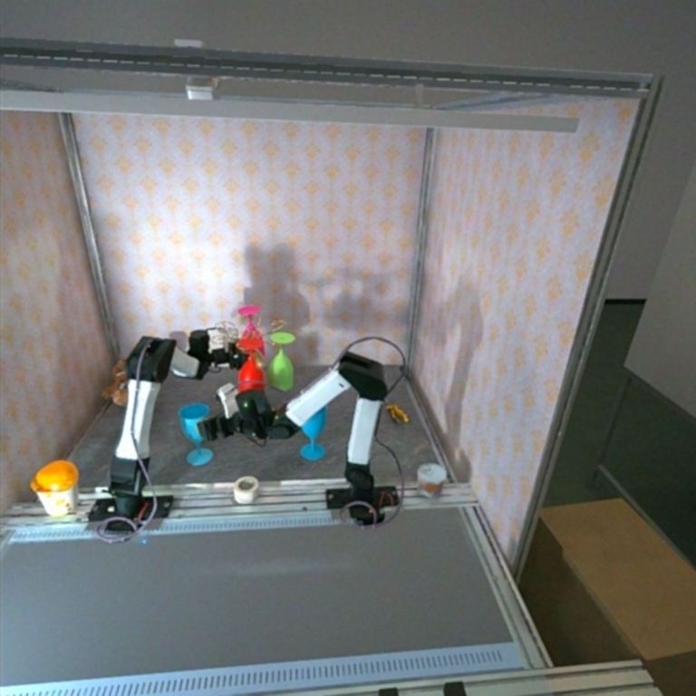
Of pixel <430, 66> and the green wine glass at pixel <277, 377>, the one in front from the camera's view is pixel <430, 66>.
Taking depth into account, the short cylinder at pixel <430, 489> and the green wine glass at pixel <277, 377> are 0.6 meters apart.
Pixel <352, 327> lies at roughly 1.9 meters from the camera.
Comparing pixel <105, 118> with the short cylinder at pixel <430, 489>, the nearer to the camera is the short cylinder at pixel <430, 489>.
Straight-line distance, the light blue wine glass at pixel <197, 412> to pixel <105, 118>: 1.0 meters.
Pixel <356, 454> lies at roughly 1.1 meters from the camera.
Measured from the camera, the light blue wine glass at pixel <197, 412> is 1.3 meters away.
